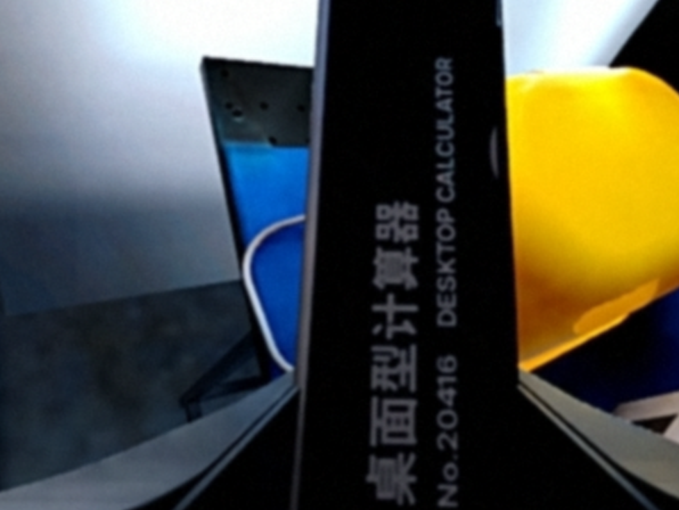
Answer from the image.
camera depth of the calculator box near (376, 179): 99 millimetres.
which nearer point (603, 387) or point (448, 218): Point (448, 218).
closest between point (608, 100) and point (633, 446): Point (633, 446).
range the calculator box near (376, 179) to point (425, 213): 11 millimetres.
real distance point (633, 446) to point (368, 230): 53 millimetres.
